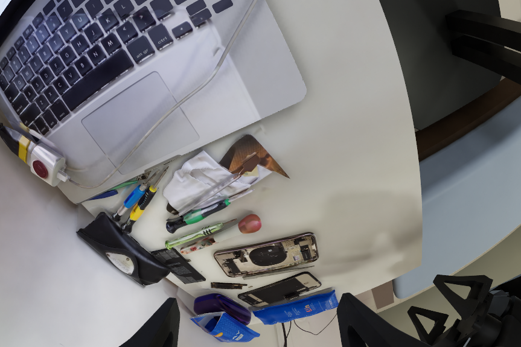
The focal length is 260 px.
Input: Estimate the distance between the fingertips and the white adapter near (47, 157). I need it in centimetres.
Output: 26.9 cm
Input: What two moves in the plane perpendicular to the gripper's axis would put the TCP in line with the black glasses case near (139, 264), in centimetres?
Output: 16.3 cm left, 18.4 cm down
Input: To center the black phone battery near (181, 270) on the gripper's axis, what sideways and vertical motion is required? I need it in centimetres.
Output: 10.6 cm left, 21.5 cm down
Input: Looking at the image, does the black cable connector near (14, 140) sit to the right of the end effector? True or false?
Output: False
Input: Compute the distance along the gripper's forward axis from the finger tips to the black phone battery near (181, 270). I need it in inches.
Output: 9.0 in
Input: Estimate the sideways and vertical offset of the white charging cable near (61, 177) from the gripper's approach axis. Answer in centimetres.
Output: 21.5 cm left, 1.6 cm down
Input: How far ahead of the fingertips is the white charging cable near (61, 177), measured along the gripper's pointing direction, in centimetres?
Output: 15.2 cm
